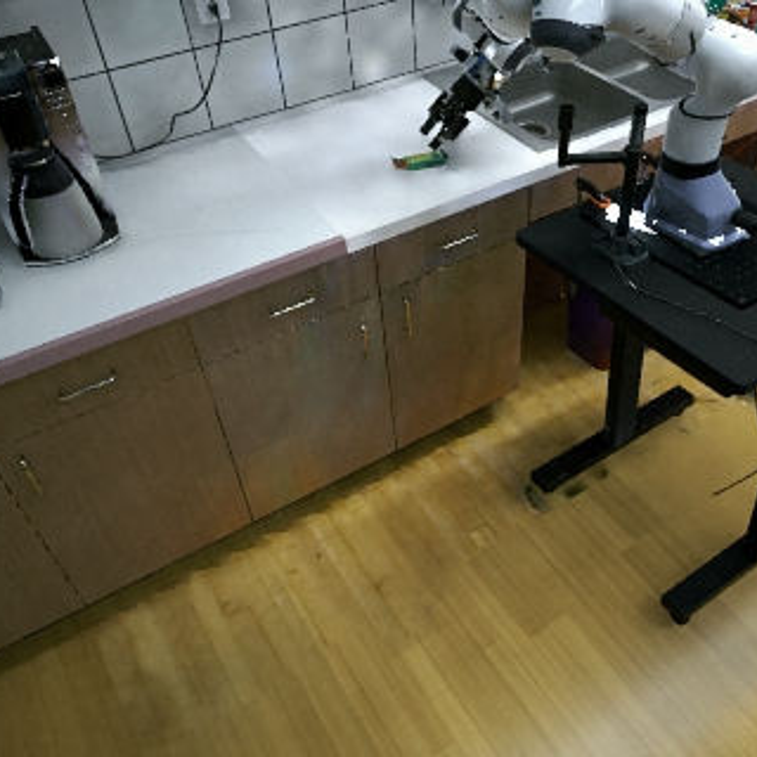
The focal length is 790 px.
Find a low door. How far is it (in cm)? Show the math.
Pixel: (292, 438)
Endpoints: (227, 441), (387, 379)
Size in the image = sqrt((387 - 227)^2 + (441 - 379)^2) = 172 px
Actual size: about 42.6 cm
Distance from the camera = focal length * actual size / size in the image = 790 * 42.6 / 172 = 195.7 cm
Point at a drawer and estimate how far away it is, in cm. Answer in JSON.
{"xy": [5, 405], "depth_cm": 146.3}
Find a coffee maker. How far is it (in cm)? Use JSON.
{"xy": [17, 81], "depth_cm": 140.2}
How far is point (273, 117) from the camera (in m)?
2.052
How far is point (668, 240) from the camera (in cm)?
160.6
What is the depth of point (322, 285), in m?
1.722
